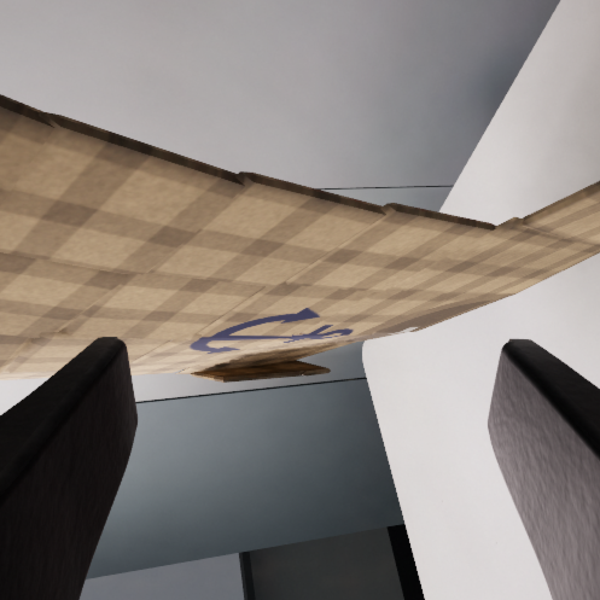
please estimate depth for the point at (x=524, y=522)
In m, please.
approx. 0.110 m
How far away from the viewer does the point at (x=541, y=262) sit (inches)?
approx. 14.2 in
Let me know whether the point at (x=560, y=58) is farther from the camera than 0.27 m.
yep
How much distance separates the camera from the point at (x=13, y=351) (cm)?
approx. 32.2 cm
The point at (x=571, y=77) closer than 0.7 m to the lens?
yep
